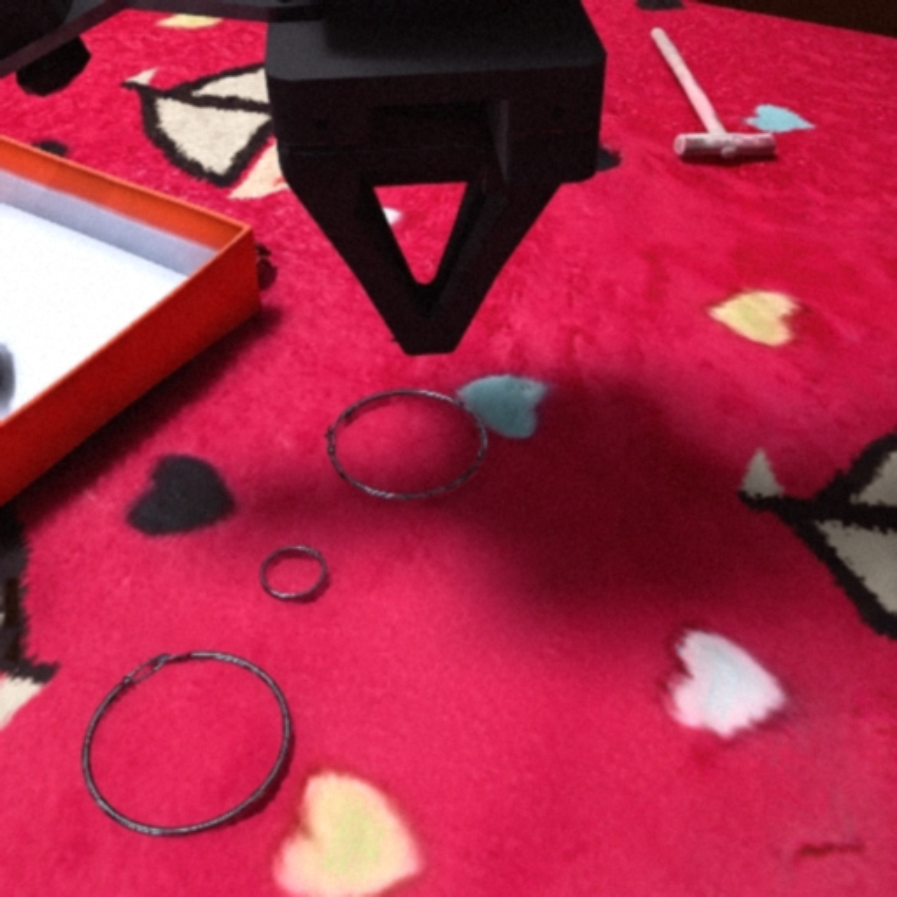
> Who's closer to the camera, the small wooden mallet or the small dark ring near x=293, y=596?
The small dark ring
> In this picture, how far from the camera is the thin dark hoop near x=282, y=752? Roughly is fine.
About 0.25 m
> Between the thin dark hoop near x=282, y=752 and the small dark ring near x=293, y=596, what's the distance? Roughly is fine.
About 0.05 m
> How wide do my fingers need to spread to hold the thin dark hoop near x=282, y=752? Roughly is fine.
About 0.05 m
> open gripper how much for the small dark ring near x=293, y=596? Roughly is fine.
About 0.02 m
